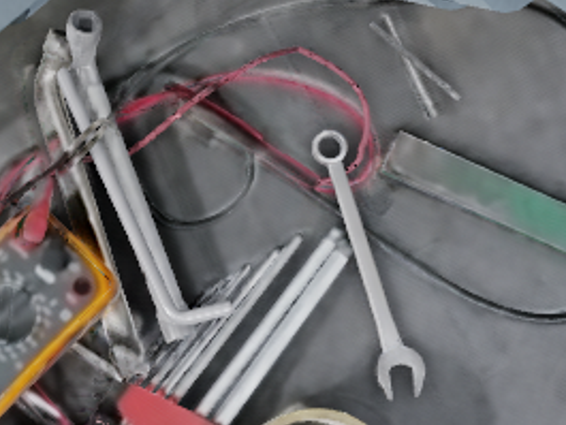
The distance between the lens and the orange multimeter at 11,295 is 33.4 inches.
The distance between the lens and the green flat bar at 509,197 is 36.0 inches.
The distance from the camera to the point at 197,315 is 34.3 inches.
From where the picture was taken, the point at 156,402 is about 34.2 inches away.
